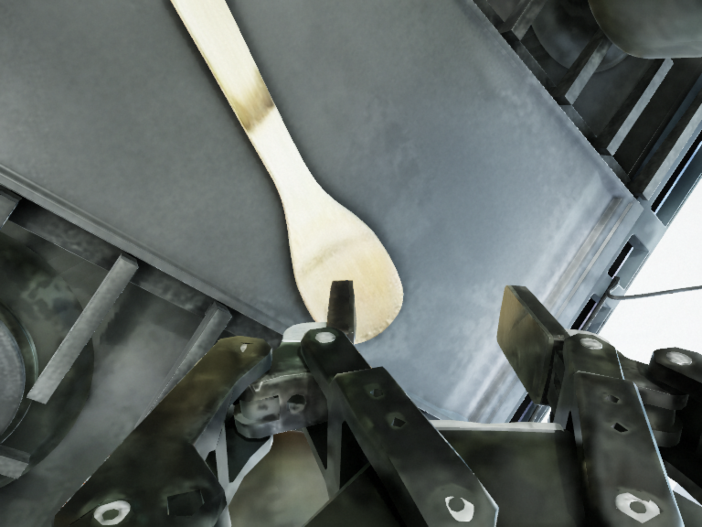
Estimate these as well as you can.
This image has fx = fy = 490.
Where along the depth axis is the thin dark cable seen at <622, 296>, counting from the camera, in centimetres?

About 37.9 centimetres from the camera.

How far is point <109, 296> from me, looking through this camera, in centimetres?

25.3 centimetres, roughly.

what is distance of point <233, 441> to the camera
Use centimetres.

Approximately 11.7 centimetres.

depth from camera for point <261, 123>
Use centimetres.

It's roughly 26.0 centimetres from the lens.

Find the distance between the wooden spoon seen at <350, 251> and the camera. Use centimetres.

Around 30.2 centimetres.

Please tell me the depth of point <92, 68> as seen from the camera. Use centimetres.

I'd say 23.0 centimetres.

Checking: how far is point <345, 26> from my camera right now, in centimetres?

The camera is 27.2 centimetres from point <345, 26>.

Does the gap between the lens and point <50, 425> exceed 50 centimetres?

No

